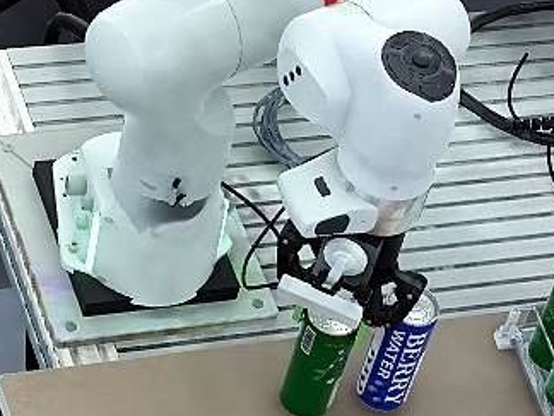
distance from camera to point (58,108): 3.00 metres.
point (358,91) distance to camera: 2.29 metres.
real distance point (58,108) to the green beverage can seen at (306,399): 0.59 metres.
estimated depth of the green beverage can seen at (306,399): 2.56 metres.
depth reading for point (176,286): 2.79 metres.
